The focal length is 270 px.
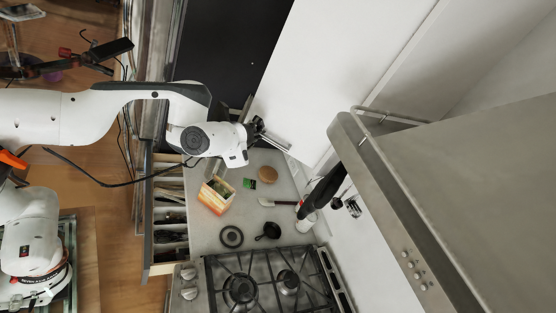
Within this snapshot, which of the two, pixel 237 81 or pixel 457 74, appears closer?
pixel 457 74

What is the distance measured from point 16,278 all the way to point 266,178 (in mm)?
1031

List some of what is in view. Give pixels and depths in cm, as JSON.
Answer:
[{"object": "slotted turner", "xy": [355, 217], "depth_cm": 103.3}, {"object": "hanging black oven mitt", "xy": [322, 190], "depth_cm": 79.0}, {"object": "hanging ladle", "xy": [338, 203], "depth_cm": 104.5}, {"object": "counter drawer", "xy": [166, 268], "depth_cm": 113.3}]

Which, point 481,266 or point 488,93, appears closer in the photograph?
point 481,266

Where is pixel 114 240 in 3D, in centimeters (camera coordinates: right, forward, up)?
(-111.9, 185.9, -57.4)

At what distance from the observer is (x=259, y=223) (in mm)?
1334

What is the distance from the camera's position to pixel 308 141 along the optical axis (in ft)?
3.014

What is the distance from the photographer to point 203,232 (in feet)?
3.889

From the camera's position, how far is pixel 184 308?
3.133ft

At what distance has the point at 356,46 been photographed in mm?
711

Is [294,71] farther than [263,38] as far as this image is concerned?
No

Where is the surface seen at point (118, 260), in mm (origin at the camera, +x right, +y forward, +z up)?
(-1045, 1789, -683)

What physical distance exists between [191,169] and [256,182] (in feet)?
1.152

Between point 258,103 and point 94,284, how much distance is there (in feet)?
3.058

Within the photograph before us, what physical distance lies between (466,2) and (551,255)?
515mm

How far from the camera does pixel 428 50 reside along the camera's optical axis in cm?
66.3

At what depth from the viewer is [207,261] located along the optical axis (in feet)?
3.494

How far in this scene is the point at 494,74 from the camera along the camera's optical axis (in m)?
0.774
